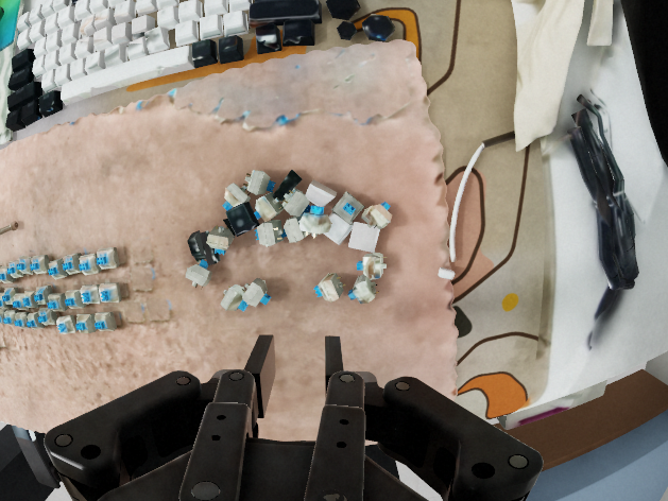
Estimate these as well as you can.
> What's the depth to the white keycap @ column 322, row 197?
8.0 in
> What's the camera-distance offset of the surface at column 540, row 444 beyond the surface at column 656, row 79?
31.3 in
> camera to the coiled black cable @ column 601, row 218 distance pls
8.6 in
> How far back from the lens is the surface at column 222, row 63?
8.0 in
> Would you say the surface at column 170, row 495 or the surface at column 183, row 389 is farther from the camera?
the surface at column 183, row 389
